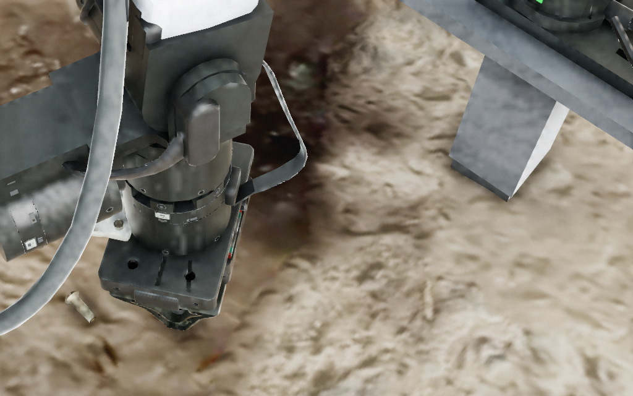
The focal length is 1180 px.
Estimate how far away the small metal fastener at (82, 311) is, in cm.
72.9
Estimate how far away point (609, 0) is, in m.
0.65
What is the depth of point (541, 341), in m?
0.74
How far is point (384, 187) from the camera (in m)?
0.80
